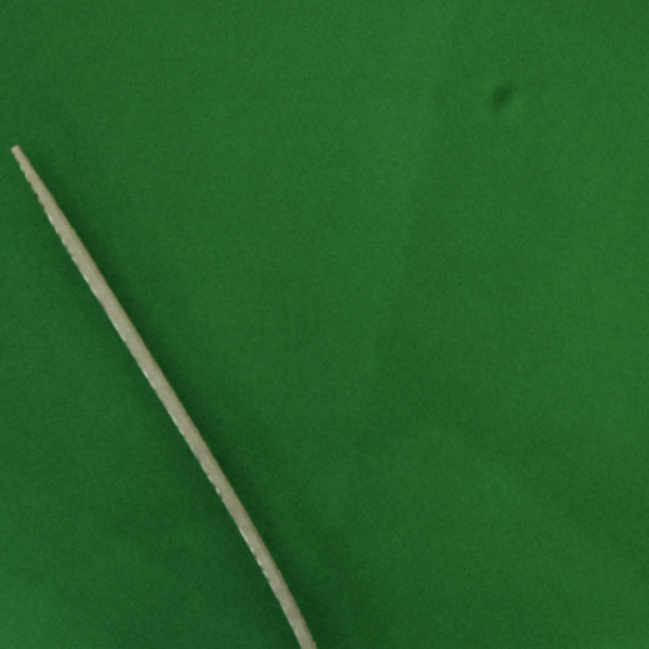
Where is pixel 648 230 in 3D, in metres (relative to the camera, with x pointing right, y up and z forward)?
(0.043, 0.012, 0.099)

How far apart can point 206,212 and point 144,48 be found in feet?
0.066

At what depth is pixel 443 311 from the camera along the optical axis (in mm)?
98

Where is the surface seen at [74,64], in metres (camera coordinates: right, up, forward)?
(-0.030, 0.031, 0.088)

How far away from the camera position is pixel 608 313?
0.100 meters

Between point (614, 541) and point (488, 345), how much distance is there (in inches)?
1.47

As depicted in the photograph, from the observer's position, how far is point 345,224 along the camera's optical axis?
9.4 cm

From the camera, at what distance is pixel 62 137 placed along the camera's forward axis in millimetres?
89

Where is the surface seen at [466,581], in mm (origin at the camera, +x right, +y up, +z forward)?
(22, -39, 105)

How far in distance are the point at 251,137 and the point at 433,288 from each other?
31mm

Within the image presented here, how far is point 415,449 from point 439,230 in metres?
0.030

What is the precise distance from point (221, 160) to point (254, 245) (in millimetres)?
11

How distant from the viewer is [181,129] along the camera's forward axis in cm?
9.0

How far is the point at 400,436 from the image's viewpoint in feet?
0.328

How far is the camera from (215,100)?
0.090 metres

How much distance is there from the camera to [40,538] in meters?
0.097

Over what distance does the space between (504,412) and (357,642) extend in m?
0.042

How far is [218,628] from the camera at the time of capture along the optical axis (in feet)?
0.335
